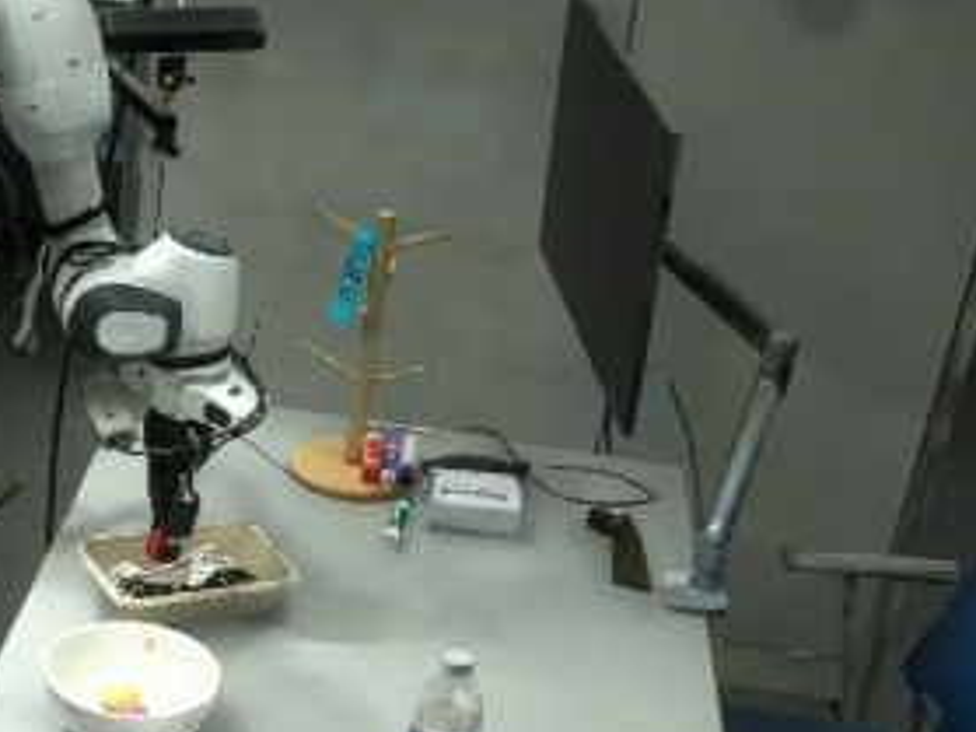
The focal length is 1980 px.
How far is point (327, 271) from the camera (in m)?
3.192
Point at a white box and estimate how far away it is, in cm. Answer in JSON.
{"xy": [470, 509], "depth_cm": 240.7}
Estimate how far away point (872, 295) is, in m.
3.078
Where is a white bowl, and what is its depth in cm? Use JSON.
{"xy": [176, 705], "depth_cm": 199.6}
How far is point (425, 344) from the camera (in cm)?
322.6
